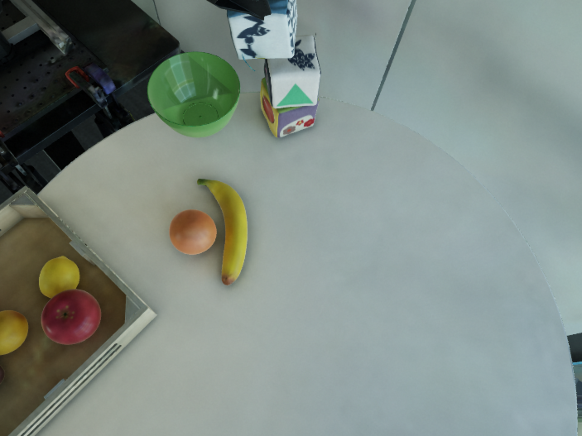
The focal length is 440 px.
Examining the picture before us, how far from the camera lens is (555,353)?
684 millimetres

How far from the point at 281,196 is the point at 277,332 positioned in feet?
0.748

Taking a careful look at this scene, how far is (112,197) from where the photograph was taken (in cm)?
73.4

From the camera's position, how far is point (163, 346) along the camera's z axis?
2.132ft

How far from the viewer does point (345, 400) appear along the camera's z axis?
63.9 cm

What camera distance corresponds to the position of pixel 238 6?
1.706 feet

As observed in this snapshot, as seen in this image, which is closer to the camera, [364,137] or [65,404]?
[65,404]

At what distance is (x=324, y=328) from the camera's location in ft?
2.215

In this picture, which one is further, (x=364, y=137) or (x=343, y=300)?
(x=364, y=137)

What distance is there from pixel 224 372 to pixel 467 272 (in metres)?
0.418

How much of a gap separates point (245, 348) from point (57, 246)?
0.338 meters

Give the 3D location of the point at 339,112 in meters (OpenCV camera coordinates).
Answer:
(0.092, -0.198, 0.830)

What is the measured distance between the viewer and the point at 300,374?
648 millimetres

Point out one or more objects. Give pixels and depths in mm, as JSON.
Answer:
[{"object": "plush cube", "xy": [295, 73], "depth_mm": 655}, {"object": "green bowl", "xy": [196, 109], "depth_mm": 807}, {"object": "orange", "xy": [197, 228], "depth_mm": 648}, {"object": "large red apple", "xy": [77, 320], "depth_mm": 584}, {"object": "yellow banana", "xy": [228, 210], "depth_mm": 697}]

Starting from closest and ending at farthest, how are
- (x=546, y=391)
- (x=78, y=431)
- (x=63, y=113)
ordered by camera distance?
(x=78, y=431) < (x=546, y=391) < (x=63, y=113)

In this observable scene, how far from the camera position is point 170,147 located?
778mm

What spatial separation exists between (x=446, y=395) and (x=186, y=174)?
542 mm

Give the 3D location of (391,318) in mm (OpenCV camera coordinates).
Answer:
(156, 157, 688)
